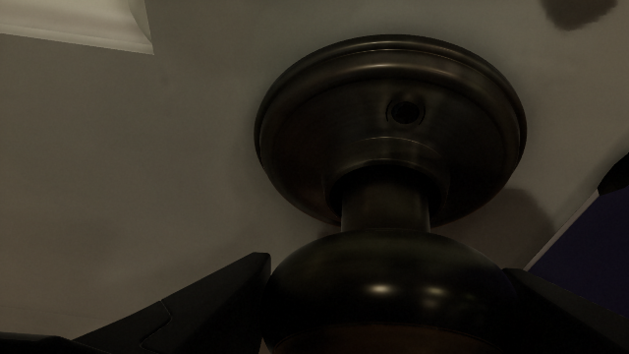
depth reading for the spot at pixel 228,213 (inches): 6.4
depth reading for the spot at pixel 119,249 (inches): 7.4
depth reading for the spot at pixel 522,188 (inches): 5.4
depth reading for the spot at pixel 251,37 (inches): 4.2
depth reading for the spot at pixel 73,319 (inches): 11.7
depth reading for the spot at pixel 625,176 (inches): 4.9
